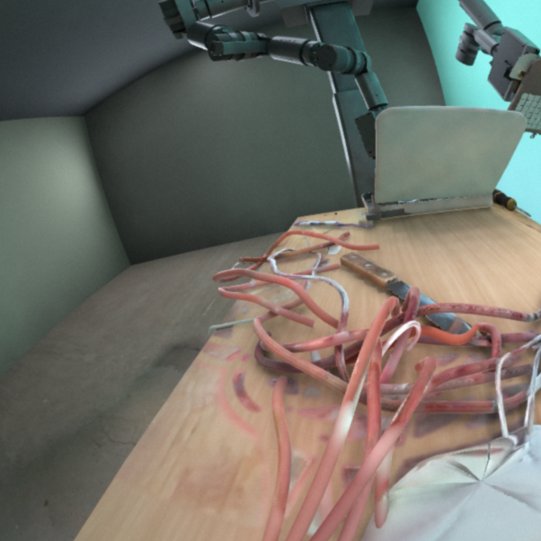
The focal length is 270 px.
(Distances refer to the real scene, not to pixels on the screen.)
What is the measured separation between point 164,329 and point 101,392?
2.229 ft

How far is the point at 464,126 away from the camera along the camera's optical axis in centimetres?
26.3

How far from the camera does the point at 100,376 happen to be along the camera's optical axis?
4.722 ft

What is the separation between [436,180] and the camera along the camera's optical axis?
1.231 ft

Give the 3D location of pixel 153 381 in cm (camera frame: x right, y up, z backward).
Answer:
(-66.3, -62.3, -132.2)

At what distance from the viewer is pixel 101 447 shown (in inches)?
35.73

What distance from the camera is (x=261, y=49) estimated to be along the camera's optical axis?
1.743 ft

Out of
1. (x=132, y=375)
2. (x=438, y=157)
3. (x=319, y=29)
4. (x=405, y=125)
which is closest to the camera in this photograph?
(x=405, y=125)

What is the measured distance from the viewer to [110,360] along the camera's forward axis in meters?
1.599

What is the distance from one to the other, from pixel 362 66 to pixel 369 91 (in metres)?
0.056

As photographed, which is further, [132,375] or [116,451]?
[132,375]

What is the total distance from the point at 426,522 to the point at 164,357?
1684mm

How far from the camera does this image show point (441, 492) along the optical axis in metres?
0.072

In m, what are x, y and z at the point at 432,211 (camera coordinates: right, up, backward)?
(0.308, 0.112, -0.436)

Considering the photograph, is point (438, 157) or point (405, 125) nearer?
point (405, 125)

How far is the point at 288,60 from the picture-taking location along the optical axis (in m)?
0.497

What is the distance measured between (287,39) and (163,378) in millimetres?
1569
